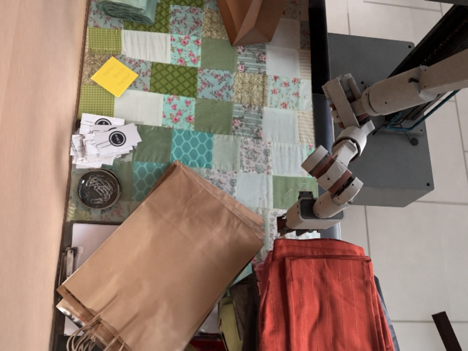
How wide must the gripper open to fit around the yellow sticky note seen at 115,70? (Unit: cm) Digits only.
Answer: 7.8
How wide must the gripper open to fit around the white label tag seen at 106,139? (Unit: cm) Digits only.
Answer: 4.6
I need the actual distance from the yellow sticky note seen at 115,70 to the flat kraft paper bags seen at 188,242, not the on-screen one. (Unit: cm) Digits only.
Answer: 44.3
What's the distance to the flat kraft paper bags seen at 188,242 from the camera position? (Unit: cm) Digits only.
Answer: 112.0
